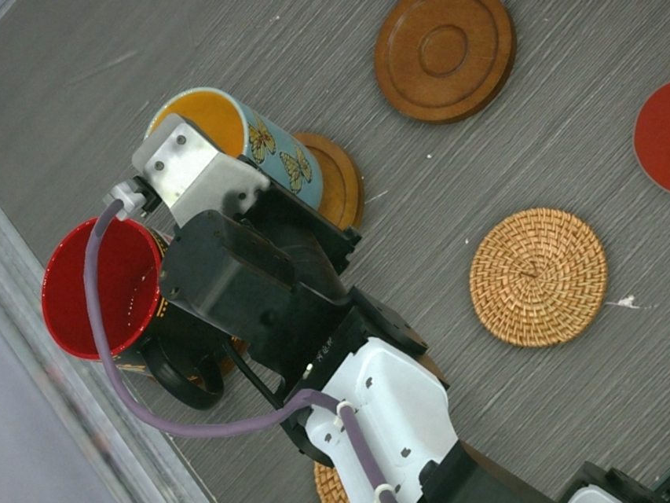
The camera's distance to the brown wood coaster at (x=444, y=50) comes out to 115.5 centimeters.
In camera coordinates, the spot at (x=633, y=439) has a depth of 103.0 centimeters.
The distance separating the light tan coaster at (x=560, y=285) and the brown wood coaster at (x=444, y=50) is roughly 20.4 centimeters.
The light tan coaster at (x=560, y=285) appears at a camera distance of 106.9 centimeters.
